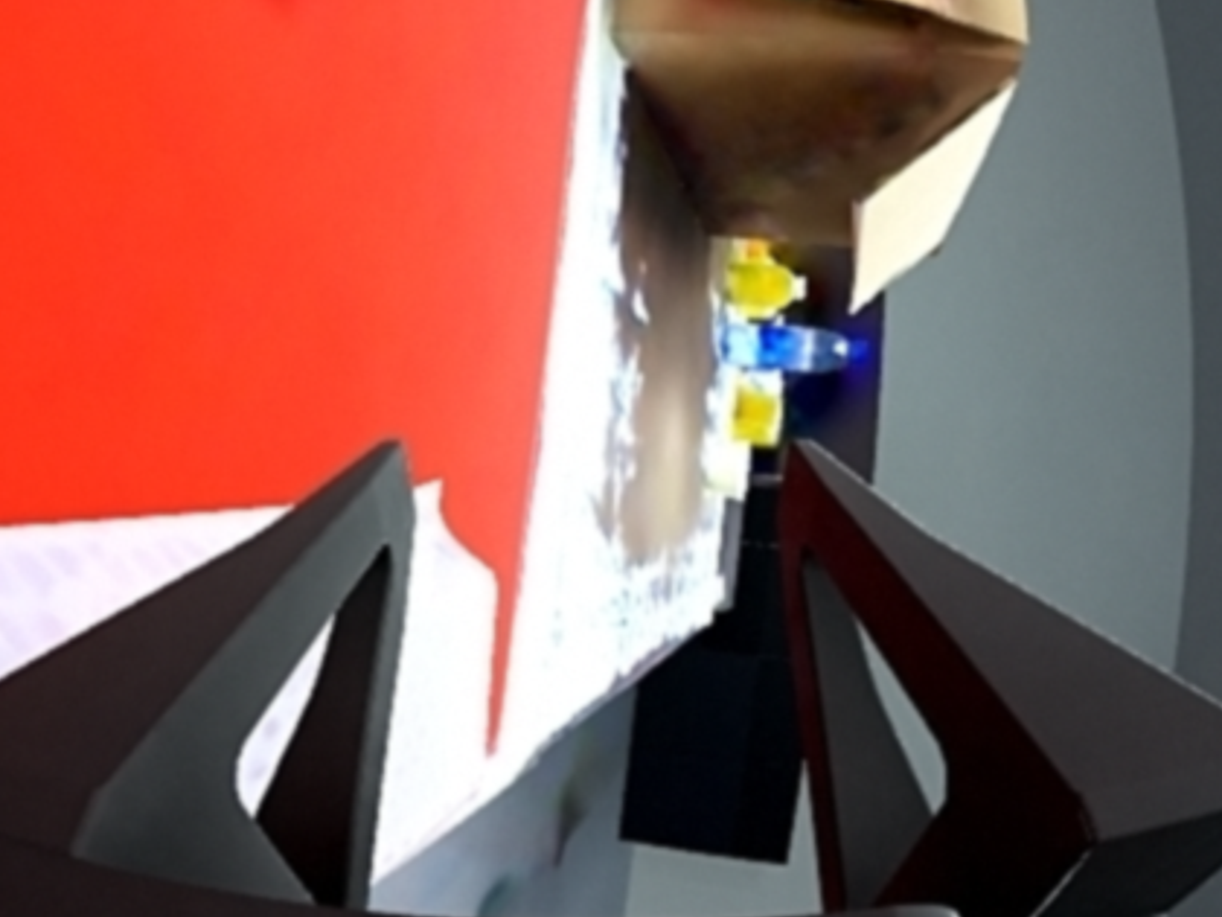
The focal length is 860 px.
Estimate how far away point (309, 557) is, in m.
0.08
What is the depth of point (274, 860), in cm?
6.6
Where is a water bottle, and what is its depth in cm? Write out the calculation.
Position in the image: (827, 347)
Opposite edges: (721, 343), (863, 353)
Size in pixels = √((863 − 721)² + (353 − 343)²) = 142 px
Physical size ≈ 20.2 cm
Depth = focal length × physical size / size in pixels = 860 × 20.2 / 142 = 122.3 cm
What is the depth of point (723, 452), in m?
1.10
